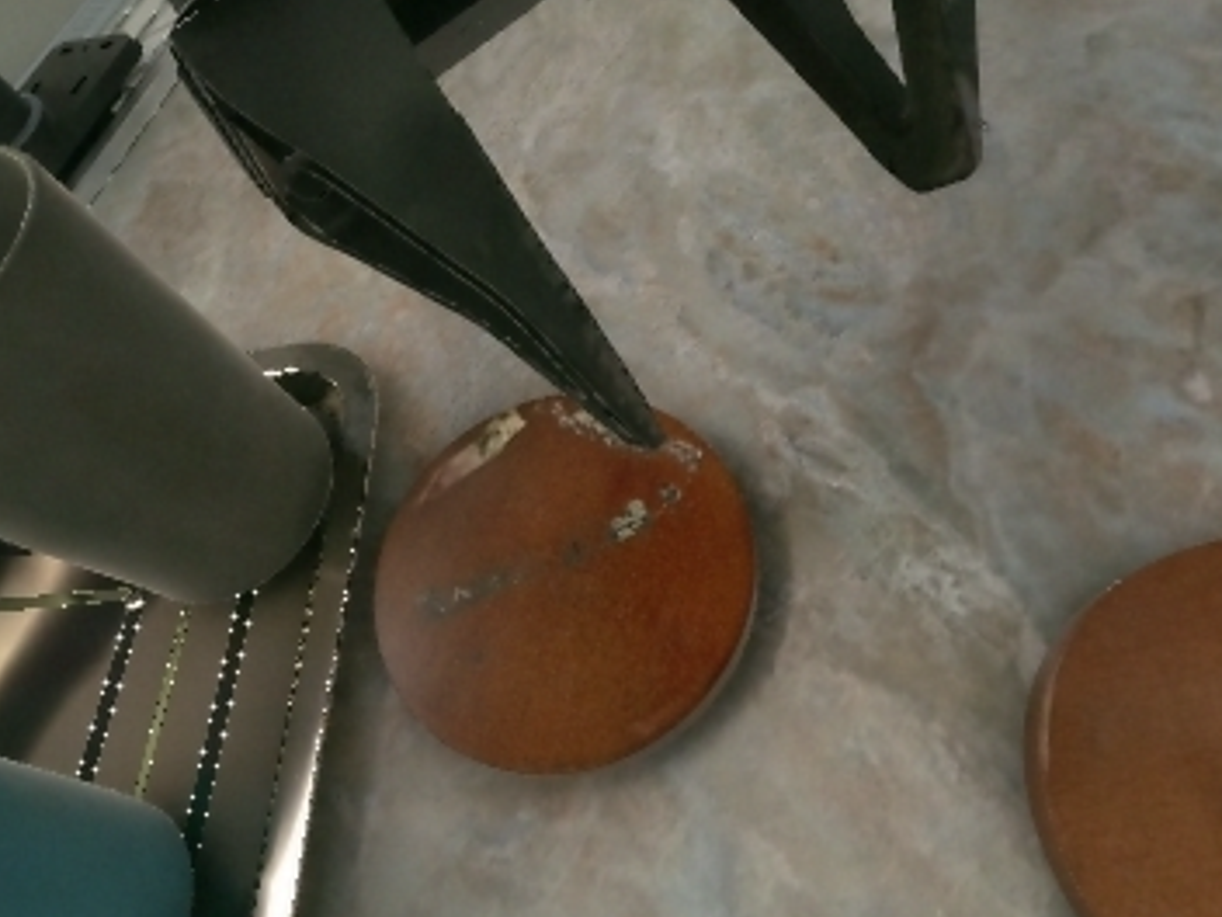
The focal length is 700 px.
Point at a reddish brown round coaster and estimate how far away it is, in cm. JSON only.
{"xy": [571, 665], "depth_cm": 17.8}
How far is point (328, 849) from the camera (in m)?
0.185
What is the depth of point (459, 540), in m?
0.203
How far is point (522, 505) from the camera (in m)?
0.202
